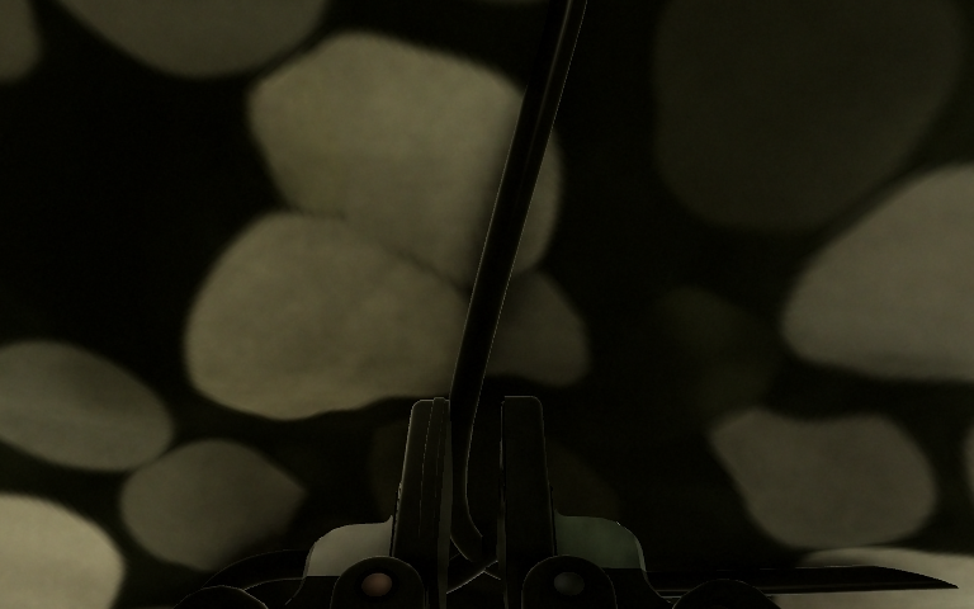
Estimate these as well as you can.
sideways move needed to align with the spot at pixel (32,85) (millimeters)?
That's 74 millimeters left.

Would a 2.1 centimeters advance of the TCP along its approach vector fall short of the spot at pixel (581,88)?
no

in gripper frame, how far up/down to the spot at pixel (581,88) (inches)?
Move the gripper 2.4 inches up.

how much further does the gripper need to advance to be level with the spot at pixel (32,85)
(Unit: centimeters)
2.2 centimeters more.

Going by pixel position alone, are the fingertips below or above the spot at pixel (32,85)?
The fingertips appear below the spot at pixel (32,85) in the image.

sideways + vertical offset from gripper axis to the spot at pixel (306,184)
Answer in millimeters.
Move 28 millimeters left and 44 millimeters up.

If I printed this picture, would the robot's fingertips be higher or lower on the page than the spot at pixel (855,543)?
In the picture, the robot's fingertips appear higher than the spot at pixel (855,543).

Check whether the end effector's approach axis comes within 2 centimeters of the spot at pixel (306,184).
no

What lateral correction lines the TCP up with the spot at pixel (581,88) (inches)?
About 0.6 inches right, I think.

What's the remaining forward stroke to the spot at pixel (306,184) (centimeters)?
That'd be 1.4 centimeters.

